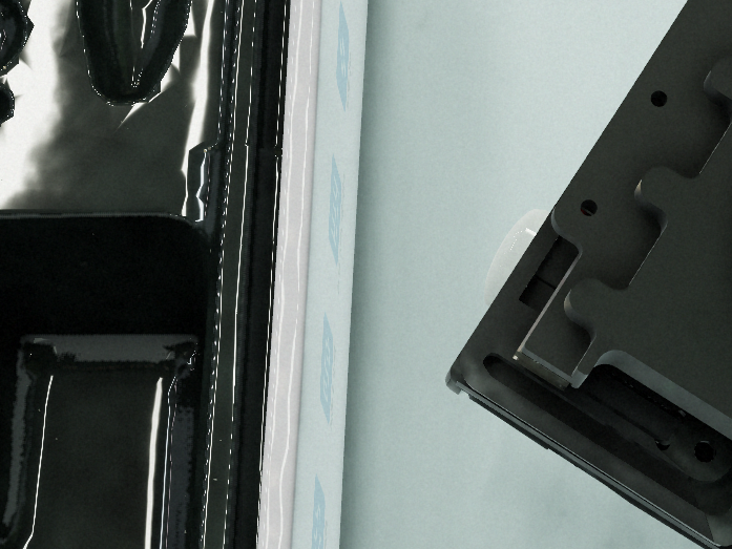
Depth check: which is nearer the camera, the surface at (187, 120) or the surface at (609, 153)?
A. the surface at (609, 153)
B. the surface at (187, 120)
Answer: A
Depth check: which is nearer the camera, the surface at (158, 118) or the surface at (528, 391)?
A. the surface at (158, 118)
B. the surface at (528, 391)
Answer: B
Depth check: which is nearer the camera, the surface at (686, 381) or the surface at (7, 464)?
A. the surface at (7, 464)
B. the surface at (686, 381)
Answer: B
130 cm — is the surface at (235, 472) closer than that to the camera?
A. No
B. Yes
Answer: B
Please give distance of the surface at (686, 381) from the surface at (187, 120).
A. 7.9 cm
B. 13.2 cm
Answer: B
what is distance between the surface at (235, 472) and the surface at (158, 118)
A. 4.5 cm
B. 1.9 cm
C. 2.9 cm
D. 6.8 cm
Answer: D
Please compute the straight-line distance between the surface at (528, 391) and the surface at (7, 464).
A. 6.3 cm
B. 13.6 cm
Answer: B
